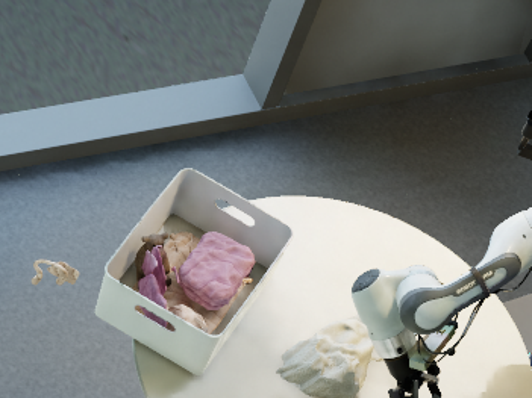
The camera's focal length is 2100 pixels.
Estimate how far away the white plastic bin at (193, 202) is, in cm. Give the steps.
Actual span ~ 30.6 cm
Edges: (130, 233), (251, 305)
Span in the image = sqrt((251 - 130)**2 + (305 - 233)**2) = 141 px
Depth = focal length * actual span / span in the image = 2100 * 30.6 / 141 = 455.7 cm
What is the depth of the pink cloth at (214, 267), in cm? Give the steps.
Actual span ~ 13.4 cm
Edges: (194, 248), (237, 290)
Span in the image = sqrt((237 - 194)**2 + (290 - 248)**2) = 60 px
Depth = focal length * actual span / span in the image = 2100 * 13.4 / 60 = 469.0 cm
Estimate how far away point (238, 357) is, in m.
4.587
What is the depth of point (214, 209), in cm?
470.3
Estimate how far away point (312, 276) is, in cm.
475.6
